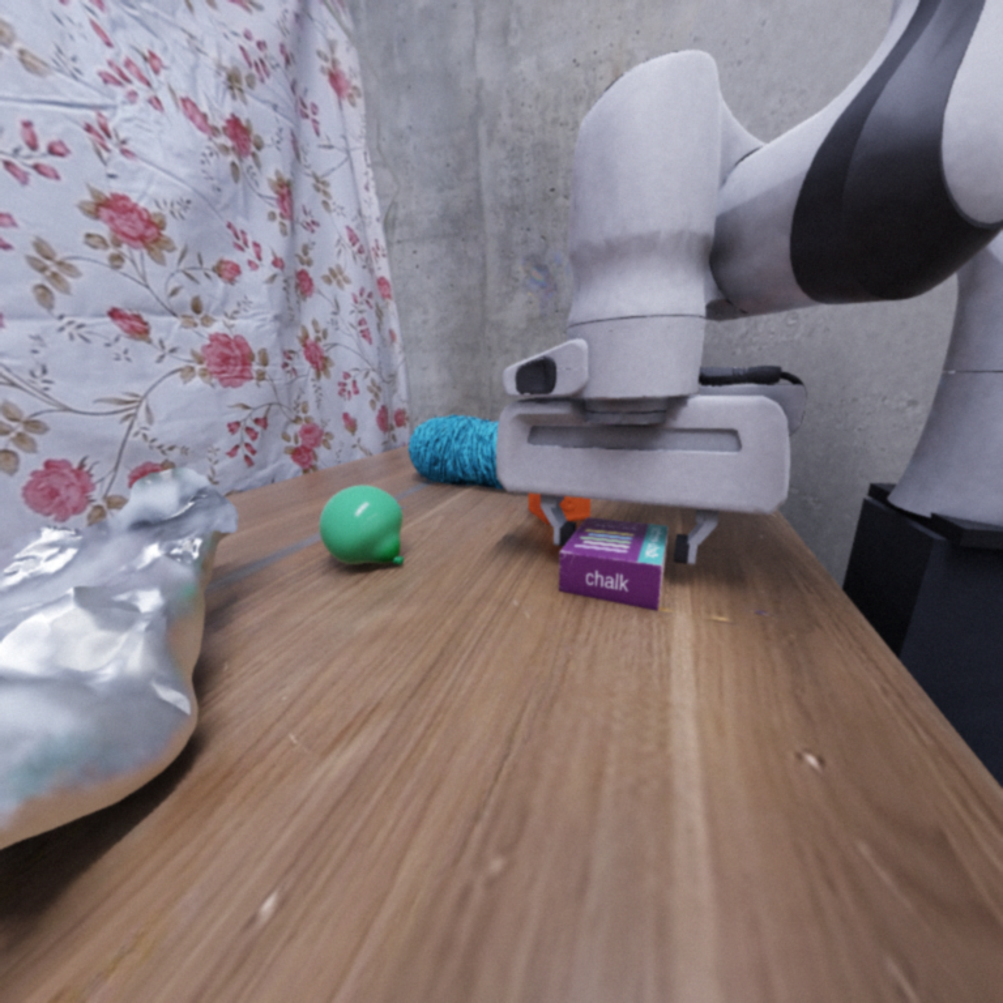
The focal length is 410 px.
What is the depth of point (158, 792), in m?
0.166
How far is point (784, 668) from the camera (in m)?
0.224
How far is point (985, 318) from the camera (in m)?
0.371
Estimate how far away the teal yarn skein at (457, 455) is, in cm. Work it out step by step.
Physical size ≈ 10.5 cm
Edges: (455, 484), (461, 415)
Size in the image = √((461 - 455)² + (484 - 415)²) = 69 px
Depth = focal length × physical size / size in the image = 410 × 10.5 / 69 = 62.4 cm
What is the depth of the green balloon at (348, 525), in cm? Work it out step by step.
Physical size ≈ 6.7 cm
Edges: (318, 525), (401, 525)
Size in the image = 401 - 318 = 83 px
Depth = focal length × physical size / size in the image = 410 × 6.7 / 83 = 33.1 cm
